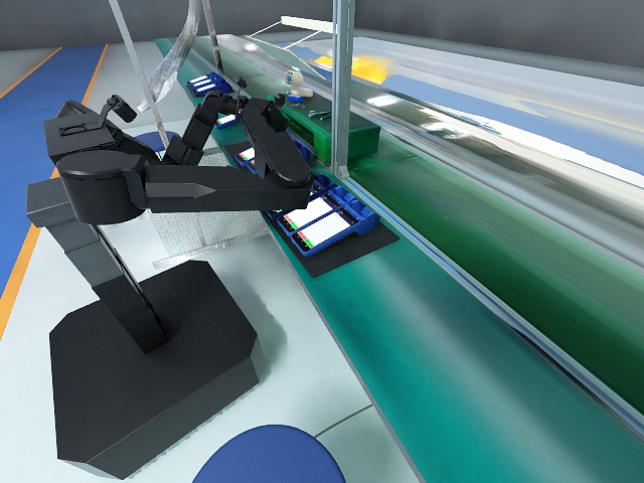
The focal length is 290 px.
The z-distance from the camera to the handheld fan located at (294, 82) is 49.4 inches.
The surface at (210, 322) lies at roughly 43.1 inches from the camera.
The nearer to the camera, of the surface at (161, 171) and the surface at (317, 240), is the surface at (161, 171).
Measured from the camera, the surface at (506, 286) is 24.6 inches away.
Between the handheld fan located at (294, 82) and the surface at (570, 250), the distance is 45.5 inches.
The estimated depth of the surface at (275, 455) from the camera is 23.4 inches.
Between the surface at (275, 455) and the surface at (49, 154), the distance is 29.0 inches.
For the surface at (49, 154) versus the surface at (570, 250), closer to the camera is the surface at (49, 154).
